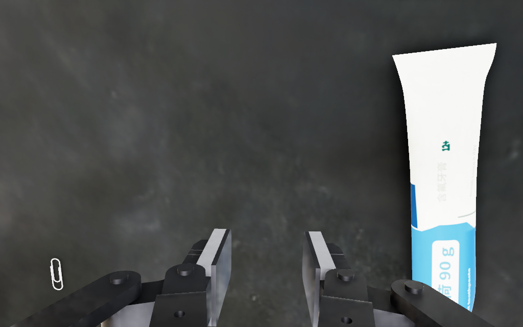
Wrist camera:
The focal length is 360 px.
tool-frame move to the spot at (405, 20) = right by 7.5 centimetres, up by 10.8 centimetres, forward by 7.3 centimetres
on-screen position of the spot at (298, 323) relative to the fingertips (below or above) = below
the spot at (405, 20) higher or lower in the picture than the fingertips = higher
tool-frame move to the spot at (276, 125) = right by 0.4 centimetres, up by 4.9 centimetres, forward by 8.1 centimetres
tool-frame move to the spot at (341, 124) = right by 4.4 centimetres, up by 5.0 centimetres, forward by 8.1 centimetres
